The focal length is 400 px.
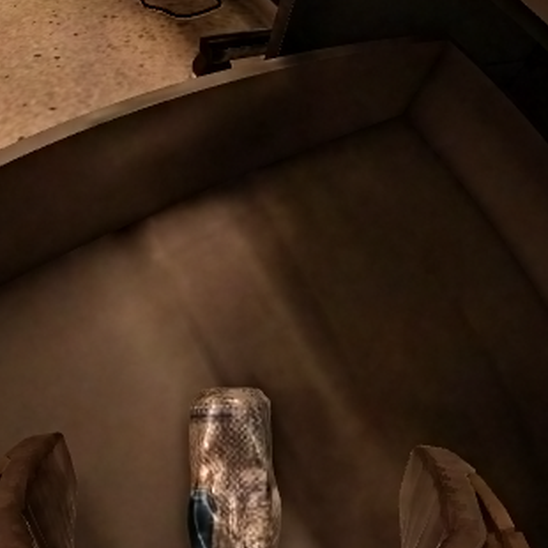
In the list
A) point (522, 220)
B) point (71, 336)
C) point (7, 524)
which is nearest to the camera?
point (7, 524)

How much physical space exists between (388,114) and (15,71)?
62.8cm

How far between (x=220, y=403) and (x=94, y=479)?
0.359 feet

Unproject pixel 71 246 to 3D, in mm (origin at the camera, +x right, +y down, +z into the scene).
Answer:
(-156, -20, 278)

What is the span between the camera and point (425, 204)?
388 mm

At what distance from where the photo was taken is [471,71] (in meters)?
0.34

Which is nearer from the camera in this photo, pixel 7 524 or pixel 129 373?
pixel 7 524

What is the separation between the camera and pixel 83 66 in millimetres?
569

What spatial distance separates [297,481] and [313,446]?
2.8cm

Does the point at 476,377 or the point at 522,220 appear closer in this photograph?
the point at 476,377

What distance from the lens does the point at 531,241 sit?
366 millimetres

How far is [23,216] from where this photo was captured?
0.707 ft

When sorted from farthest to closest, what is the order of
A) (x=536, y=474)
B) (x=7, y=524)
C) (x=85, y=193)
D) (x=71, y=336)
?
(x=536, y=474) > (x=71, y=336) > (x=85, y=193) > (x=7, y=524)

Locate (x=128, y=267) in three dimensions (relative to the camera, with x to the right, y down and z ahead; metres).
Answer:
(-0.111, -0.004, 0.290)

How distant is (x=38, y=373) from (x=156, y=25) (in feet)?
2.29

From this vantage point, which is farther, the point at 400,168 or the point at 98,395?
the point at 400,168

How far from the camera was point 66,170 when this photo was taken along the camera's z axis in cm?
20.9

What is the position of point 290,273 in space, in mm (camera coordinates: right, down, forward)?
(14, -1, 320)

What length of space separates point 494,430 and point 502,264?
0.582 feet

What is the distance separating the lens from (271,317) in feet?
0.99

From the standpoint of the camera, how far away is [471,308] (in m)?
0.35

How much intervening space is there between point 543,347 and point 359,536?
271 mm

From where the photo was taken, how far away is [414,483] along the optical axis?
9.3 cm
